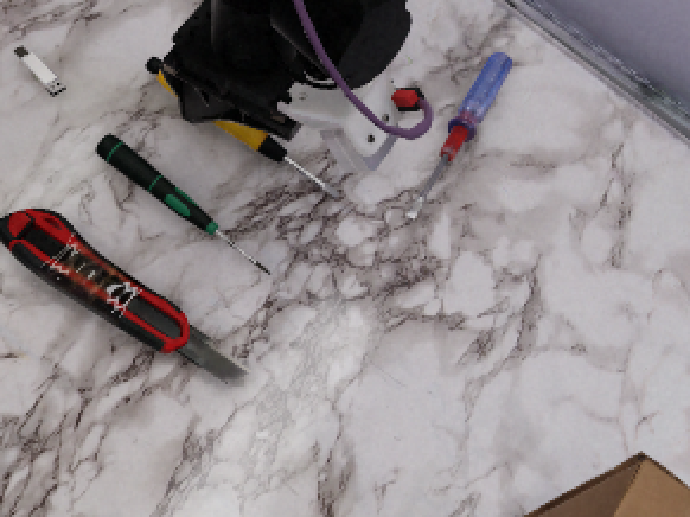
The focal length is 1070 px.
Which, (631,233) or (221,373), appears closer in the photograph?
(221,373)

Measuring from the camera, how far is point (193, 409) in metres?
0.698

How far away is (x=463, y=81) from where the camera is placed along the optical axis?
901 millimetres

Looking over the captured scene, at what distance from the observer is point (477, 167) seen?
86.3 cm

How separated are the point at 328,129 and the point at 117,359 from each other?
0.666ft

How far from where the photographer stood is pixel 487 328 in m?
0.796

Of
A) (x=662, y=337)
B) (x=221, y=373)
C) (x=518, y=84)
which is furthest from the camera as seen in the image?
(x=518, y=84)

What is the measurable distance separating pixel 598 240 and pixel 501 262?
0.094m

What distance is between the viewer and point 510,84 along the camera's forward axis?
3.007 feet

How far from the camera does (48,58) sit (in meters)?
0.786

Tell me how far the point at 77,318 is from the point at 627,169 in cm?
47.9

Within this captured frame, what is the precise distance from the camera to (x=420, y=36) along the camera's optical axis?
35.82 inches

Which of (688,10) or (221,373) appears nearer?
(221,373)

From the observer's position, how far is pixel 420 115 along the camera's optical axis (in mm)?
870

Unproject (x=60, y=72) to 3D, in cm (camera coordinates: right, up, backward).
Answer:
(-20.9, 13.7, -78.3)

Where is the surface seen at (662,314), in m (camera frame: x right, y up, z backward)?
(0.251, -0.044, -0.853)

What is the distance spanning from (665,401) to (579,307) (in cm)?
9.4
